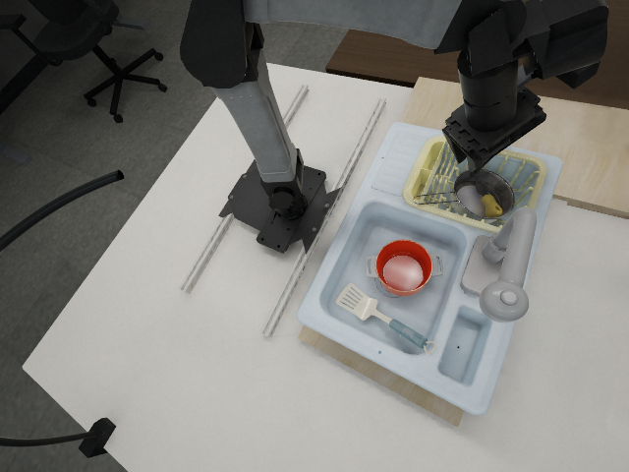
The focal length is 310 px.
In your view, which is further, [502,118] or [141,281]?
[141,281]

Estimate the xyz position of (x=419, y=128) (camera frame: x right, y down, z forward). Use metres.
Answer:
(0.191, -0.197, 0.574)

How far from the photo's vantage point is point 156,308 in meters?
0.667

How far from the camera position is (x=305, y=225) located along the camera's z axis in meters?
0.635

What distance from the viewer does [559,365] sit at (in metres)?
0.470

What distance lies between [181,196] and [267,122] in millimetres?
460

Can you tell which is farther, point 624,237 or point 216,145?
point 216,145

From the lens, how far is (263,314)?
0.607m

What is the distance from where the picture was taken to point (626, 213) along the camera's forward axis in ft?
1.719

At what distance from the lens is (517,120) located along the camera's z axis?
1.292 feet

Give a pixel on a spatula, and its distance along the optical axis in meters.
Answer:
(419,339), 0.431 meters

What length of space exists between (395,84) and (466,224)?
19.31 inches

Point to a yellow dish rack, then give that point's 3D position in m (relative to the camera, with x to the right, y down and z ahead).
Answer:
(429,166), at (0.214, -0.129, 0.583)

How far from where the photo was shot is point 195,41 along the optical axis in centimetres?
28.6

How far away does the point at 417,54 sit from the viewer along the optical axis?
0.807 m

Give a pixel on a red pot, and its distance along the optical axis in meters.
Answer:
[400,278], 0.534 meters

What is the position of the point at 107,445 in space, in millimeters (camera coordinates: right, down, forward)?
(-379, 385, 576)

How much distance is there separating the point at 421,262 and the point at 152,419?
562 millimetres

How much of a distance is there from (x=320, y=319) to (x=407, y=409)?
0.655 feet

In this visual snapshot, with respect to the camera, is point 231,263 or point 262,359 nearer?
point 262,359
